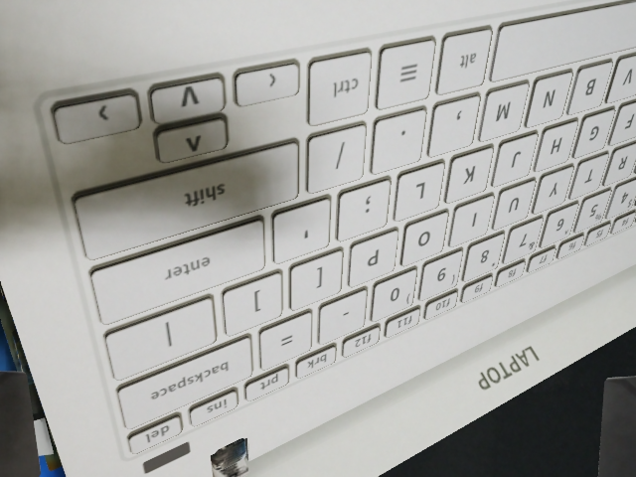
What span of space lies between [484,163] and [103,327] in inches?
4.28

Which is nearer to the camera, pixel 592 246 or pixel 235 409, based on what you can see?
pixel 235 409

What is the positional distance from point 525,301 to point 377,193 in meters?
0.103

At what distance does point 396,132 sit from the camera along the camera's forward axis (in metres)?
0.148

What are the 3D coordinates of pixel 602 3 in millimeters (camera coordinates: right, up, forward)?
(77, 64, 169)

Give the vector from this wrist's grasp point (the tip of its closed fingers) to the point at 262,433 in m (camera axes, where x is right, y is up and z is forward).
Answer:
(-0.016, -0.033, 0.102)

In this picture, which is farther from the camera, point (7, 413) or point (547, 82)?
point (547, 82)

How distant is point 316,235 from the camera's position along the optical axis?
0.151 m

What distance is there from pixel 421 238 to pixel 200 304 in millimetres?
67

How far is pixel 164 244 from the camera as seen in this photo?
0.128 meters

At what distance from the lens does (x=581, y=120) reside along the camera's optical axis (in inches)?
7.54

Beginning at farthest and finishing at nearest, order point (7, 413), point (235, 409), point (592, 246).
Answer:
point (592, 246)
point (235, 409)
point (7, 413)

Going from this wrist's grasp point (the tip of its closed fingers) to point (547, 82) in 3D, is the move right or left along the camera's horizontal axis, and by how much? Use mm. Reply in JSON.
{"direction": "right", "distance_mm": 63}

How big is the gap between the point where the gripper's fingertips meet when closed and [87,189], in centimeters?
6.4

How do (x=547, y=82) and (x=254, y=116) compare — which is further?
(x=547, y=82)

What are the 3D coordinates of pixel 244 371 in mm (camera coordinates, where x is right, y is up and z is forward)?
(-19, -34, 161)

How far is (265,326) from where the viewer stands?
15.8cm

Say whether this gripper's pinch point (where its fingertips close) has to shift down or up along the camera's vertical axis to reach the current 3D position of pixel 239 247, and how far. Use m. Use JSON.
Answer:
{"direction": "up", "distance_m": 0.022}

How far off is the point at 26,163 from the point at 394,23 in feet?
0.259

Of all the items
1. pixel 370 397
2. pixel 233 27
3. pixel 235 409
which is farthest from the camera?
pixel 370 397

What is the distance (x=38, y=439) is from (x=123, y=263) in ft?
0.178

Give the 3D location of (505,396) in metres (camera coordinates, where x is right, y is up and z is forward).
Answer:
(0.067, -0.057, 0.223)

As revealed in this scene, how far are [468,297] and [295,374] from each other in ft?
0.217

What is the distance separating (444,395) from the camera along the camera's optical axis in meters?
0.216

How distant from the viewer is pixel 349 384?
0.630 ft

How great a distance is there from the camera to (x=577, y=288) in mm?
250

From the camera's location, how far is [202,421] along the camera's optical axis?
161 millimetres
